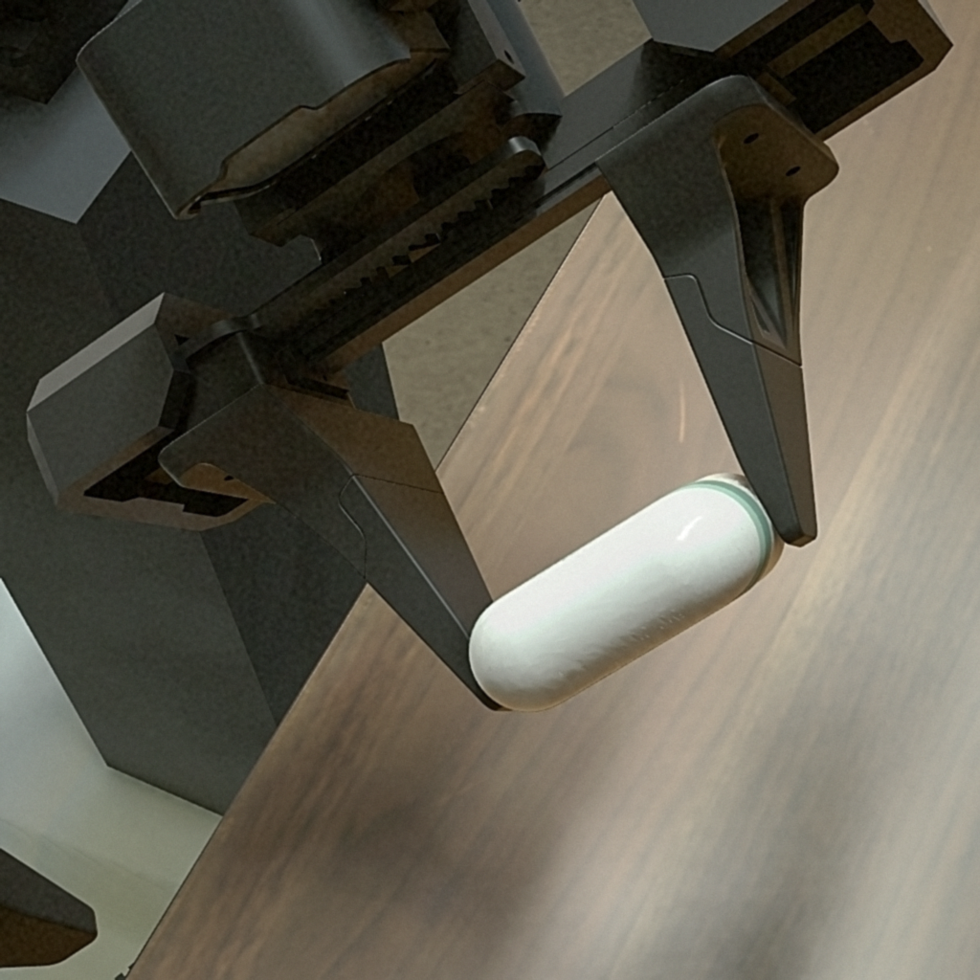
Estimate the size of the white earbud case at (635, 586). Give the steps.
Actual size: about 5.8 cm
Edges: (477, 681), (764, 509)
Apparent size = sqrt((764 - 477)^2 + (681 - 509)^2) = 335 px
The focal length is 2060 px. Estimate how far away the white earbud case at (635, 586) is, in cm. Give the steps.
Distance = focal length * actual size / apparent size = 2060 * 5.8 / 335 = 35.7 cm
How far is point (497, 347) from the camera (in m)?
1.721
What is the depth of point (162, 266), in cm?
71.5
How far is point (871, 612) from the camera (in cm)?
54.8
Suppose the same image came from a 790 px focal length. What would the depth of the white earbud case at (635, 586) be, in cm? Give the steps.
Distance = focal length * actual size / apparent size = 790 * 5.8 / 335 = 13.7 cm
